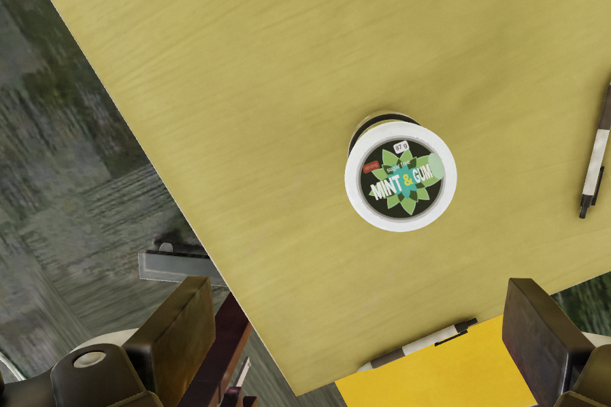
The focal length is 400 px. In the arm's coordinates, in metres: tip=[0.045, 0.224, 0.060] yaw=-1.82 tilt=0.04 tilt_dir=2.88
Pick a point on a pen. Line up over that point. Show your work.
Pen: at (598, 146)
Going straight down, the gripper lands at: (359, 212)
Error right in the image ≈ 0.217 m
Error up in the image ≈ 0.017 m
Image right, in the arm's axes = (cos(yaw), sin(yaw)) = (cos(-1.82), sin(-1.82)) = (-0.247, -0.969)
Image up, in the arm's axes = (-sin(yaw), cos(yaw)) = (0.969, -0.247)
Move = error right × image right + error up × image up = 0.217 × (-0.247, -0.969) + 0.017 × (0.969, -0.247) = (-0.037, -0.214) m
Goal = tip + move = (0.045, 0.224) + (-0.037, -0.214) = (0.008, 0.010) m
Length of the move = √((-0.037)² + (-0.214)²) = 0.217 m
Lined up already (within 0.02 m)? 0.217 ≥ 0.02, so no
